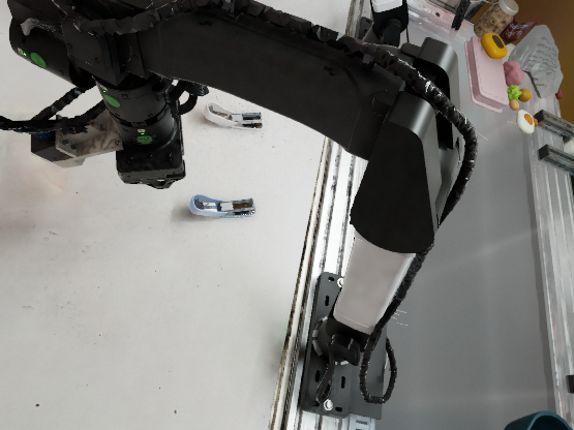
- The pink case at (482, 102) is how far from the camera?
- 103.5 cm
- The blue stapler at (247, 209) is how far from the camera?
- 69.7 cm
- The toy fried egg at (527, 127) is how far from the camera?
- 103.8 cm
- The plastic bag at (539, 55) is how far from the camera?
- 113.8 cm
- The pink lumpy toy at (511, 68) is how far from the camera?
- 108.9 cm
- The white stapler at (239, 119) is how far from the camera?
- 76.1 cm
